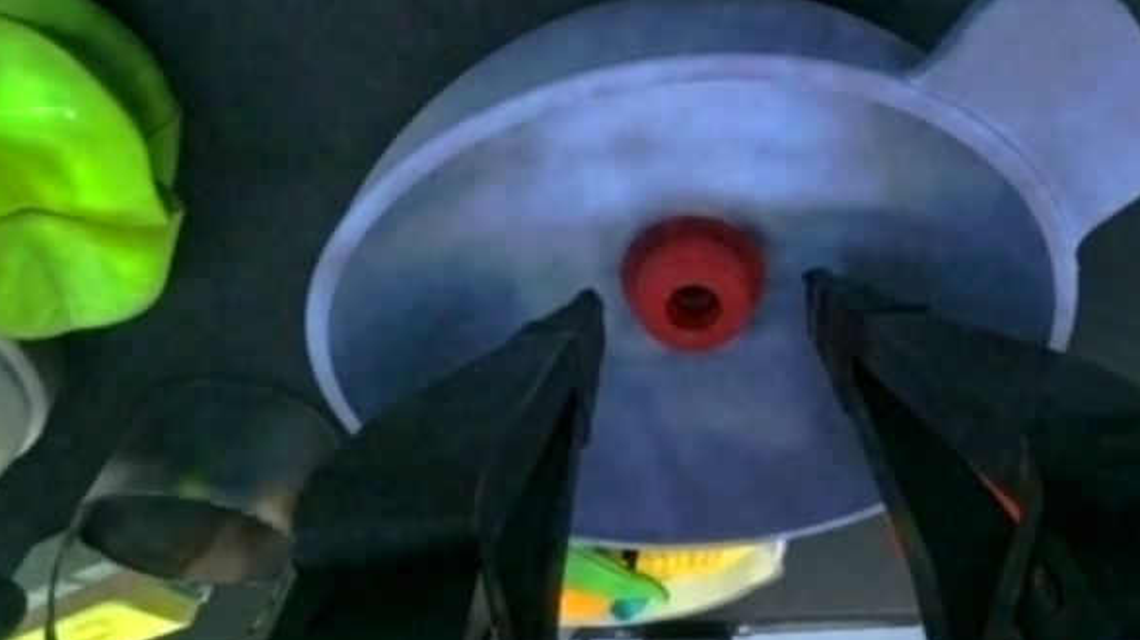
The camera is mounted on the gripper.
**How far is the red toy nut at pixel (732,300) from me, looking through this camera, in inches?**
About 6.0 inches.

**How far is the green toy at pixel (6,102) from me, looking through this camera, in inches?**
About 3.8 inches.

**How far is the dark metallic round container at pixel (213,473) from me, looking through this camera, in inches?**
About 6.9 inches.

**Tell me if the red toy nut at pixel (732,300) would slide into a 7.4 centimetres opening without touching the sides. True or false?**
True

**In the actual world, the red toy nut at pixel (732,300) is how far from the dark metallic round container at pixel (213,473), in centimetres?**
The distance is about 13.9 centimetres.

